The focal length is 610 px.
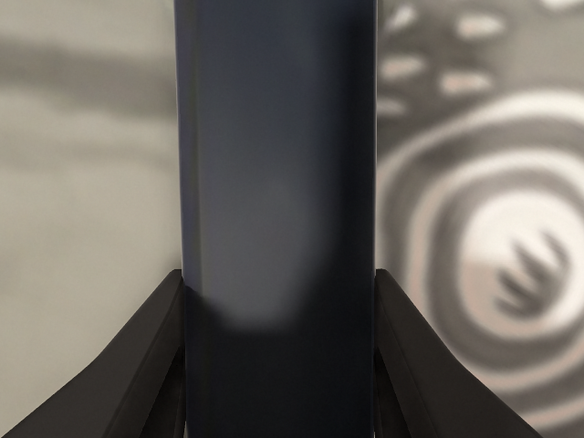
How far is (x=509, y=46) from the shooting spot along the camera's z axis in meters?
0.129

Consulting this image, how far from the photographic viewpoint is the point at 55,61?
0.422ft

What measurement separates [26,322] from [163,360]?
2.34 inches

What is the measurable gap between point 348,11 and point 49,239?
8.1 cm

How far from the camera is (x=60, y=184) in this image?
0.436 feet

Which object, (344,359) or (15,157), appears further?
(15,157)

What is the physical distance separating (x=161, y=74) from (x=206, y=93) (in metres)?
0.029

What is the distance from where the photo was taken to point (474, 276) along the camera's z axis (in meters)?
0.134

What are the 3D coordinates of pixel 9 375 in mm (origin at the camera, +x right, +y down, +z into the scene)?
(-67, 37, 144)

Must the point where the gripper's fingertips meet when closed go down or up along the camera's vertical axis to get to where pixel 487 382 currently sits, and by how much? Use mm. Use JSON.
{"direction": "down", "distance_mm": 23}

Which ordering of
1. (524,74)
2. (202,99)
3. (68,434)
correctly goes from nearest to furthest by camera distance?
1. (68,434)
2. (202,99)
3. (524,74)

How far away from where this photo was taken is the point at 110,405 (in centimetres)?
7.6

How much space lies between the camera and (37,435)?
0.233ft

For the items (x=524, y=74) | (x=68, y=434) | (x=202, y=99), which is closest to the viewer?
(x=68, y=434)

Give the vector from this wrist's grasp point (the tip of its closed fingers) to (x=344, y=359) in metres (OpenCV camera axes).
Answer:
(0.012, 0.011, -0.011)

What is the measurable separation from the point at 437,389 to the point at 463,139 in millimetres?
66

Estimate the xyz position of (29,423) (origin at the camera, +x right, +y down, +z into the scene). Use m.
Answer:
(-0.032, 0.025, 0.073)

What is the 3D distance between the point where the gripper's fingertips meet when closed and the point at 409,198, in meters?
0.035

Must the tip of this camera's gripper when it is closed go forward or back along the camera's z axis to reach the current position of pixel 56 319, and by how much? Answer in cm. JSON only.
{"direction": "forward", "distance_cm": 1.9}

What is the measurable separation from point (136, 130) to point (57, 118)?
0.056 feet

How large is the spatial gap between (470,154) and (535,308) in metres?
0.037

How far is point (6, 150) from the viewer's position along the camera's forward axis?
0.131 m

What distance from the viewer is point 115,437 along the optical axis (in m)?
0.075

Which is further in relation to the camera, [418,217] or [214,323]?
[418,217]

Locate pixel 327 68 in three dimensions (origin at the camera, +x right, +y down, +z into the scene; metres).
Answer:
(0.006, -0.026, 0.106)

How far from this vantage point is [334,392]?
11.2 cm

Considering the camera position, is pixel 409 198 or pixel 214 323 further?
pixel 409 198
